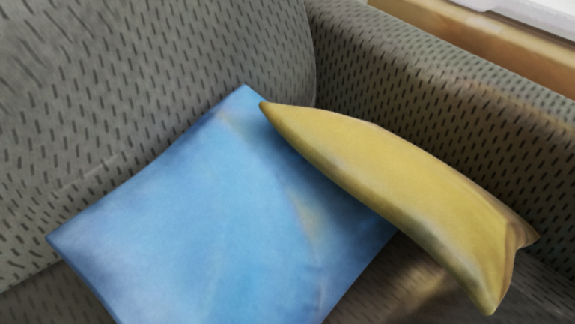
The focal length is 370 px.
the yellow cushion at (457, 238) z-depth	324 millimetres
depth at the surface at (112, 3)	341 millimetres
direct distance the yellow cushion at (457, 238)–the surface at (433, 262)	160 millimetres
